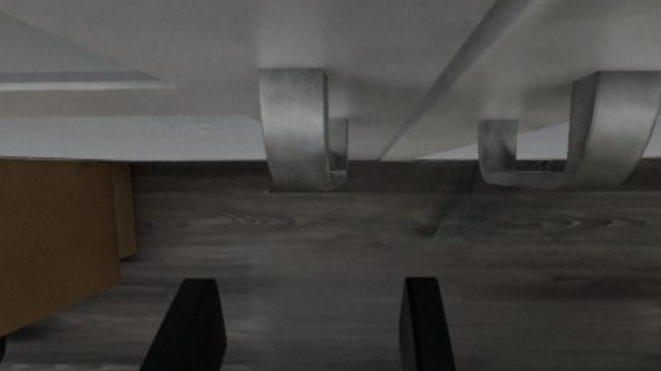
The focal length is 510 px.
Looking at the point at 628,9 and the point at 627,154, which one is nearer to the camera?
the point at 628,9

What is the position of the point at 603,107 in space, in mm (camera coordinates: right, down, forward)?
(54, -15, 101)

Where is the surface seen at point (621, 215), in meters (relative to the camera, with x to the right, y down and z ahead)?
(0.732, 0.077, 1.235)

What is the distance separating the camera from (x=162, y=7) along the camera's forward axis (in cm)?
6.8

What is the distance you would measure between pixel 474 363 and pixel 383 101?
1.275 m

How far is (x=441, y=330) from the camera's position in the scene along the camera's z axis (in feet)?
0.307

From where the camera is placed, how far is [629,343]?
123.9 centimetres

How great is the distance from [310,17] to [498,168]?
146 millimetres

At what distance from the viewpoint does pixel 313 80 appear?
10.6 cm

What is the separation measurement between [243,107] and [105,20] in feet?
0.328

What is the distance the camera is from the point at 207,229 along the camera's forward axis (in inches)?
51.99

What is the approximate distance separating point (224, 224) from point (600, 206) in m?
0.948

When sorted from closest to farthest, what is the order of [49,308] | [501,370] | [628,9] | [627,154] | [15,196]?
[628,9] < [627,154] < [15,196] < [49,308] < [501,370]

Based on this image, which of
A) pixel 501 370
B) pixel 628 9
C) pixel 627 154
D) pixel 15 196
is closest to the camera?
pixel 628 9

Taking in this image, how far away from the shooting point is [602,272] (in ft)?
4.074

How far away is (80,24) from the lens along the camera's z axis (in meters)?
0.076

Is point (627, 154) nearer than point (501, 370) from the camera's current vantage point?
Yes

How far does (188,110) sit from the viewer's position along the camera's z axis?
0.181 meters

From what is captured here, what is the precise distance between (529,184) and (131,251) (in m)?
1.293

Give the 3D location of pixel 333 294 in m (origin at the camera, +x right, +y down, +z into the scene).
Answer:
(0.010, 0.288, 1.299)

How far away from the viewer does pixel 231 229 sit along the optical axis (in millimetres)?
1316

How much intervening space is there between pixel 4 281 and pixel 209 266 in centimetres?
52.3

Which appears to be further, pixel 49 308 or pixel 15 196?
pixel 49 308
